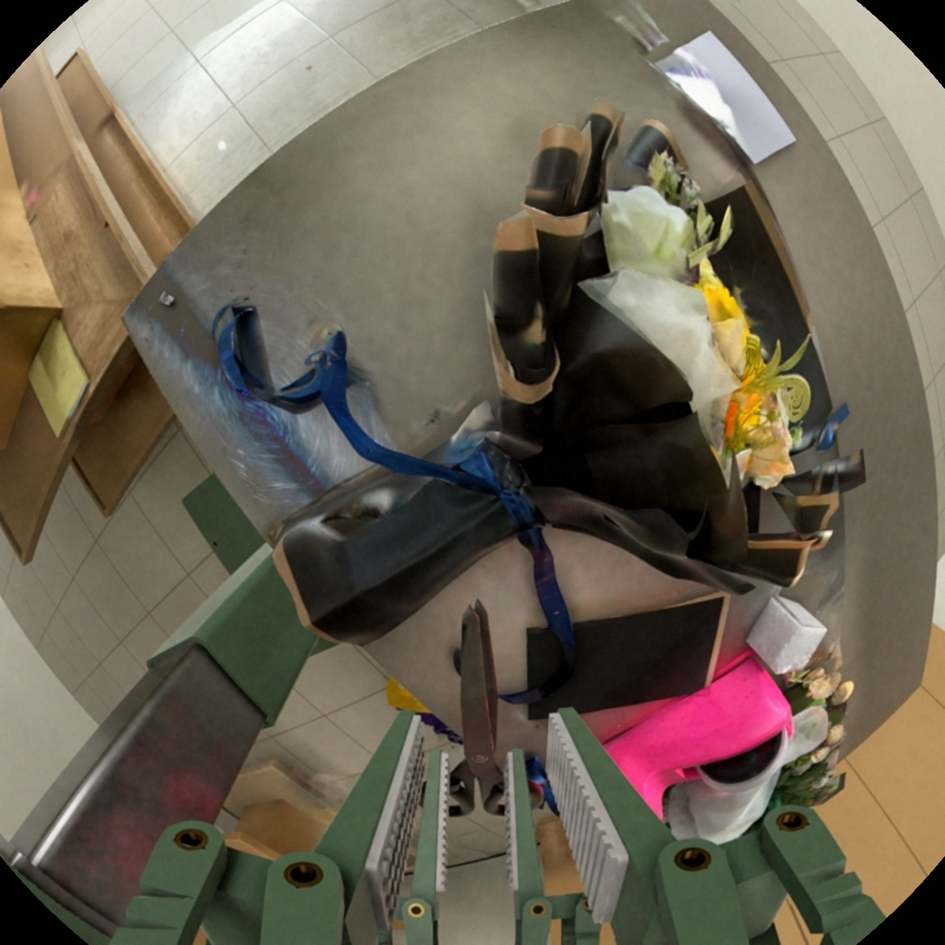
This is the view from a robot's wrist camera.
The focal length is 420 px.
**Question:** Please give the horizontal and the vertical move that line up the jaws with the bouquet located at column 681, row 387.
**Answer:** Right 3.2 inches, up 4.9 inches

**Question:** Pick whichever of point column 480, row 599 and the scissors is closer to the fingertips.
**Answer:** The scissors

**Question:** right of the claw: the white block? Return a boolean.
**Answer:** True

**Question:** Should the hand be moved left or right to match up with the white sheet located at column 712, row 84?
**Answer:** Right

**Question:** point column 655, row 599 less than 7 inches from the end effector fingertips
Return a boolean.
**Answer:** False

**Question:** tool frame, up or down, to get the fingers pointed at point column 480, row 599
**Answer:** Up

